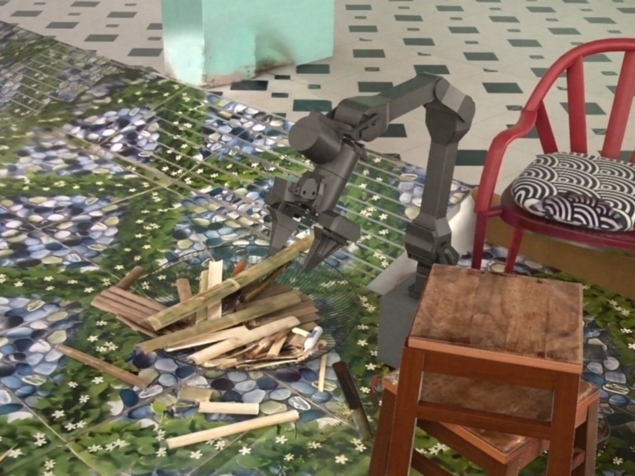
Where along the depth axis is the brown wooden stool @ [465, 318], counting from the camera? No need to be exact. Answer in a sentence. It's about 1.2 m away.
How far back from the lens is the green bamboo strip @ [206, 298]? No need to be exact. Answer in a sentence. It's 1.9 m away.
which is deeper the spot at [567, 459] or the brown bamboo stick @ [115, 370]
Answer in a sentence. The brown bamboo stick @ [115, 370] is deeper.
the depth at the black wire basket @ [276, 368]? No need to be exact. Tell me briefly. Roughly 1.7 m from the viewpoint.
